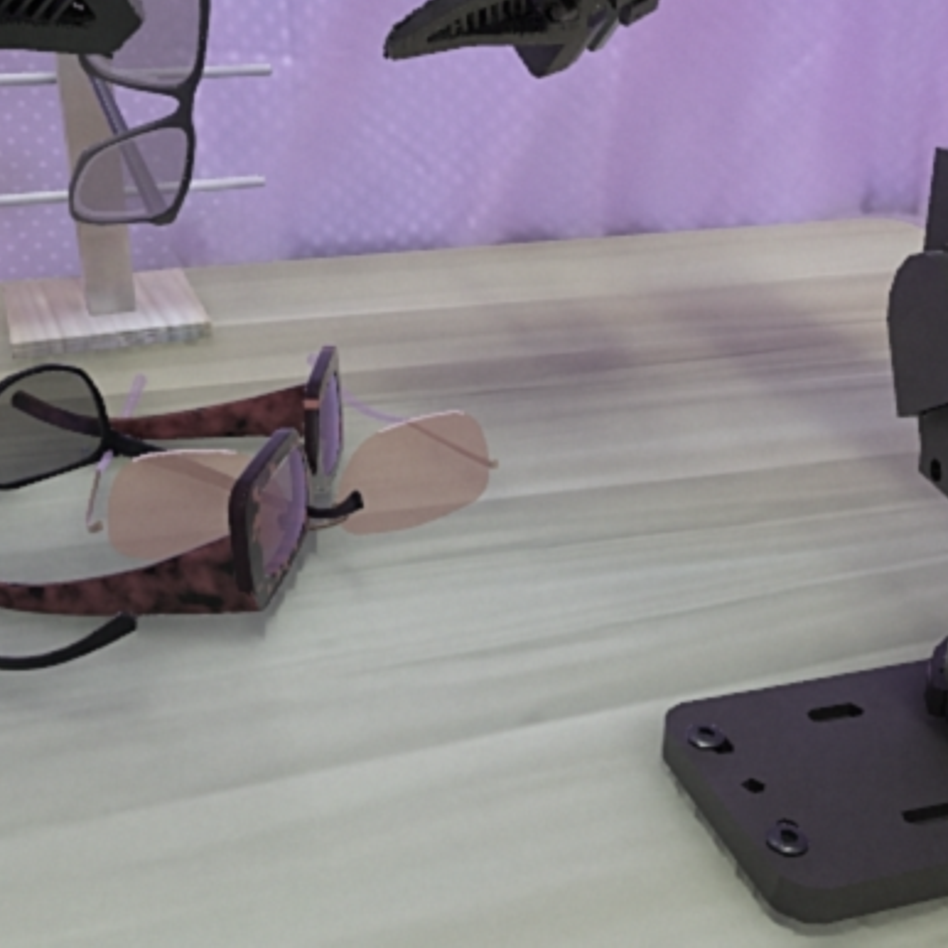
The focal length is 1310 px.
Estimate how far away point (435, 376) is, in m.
0.592
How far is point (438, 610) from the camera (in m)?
0.410
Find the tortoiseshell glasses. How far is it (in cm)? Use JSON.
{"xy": [207, 583], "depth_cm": 39.1}
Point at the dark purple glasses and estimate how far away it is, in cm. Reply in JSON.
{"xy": [114, 182], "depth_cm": 43.4}
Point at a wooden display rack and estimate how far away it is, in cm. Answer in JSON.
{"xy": [38, 330], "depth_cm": 62.9}
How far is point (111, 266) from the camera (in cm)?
64.2
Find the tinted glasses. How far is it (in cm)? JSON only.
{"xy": [416, 492], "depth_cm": 45.4}
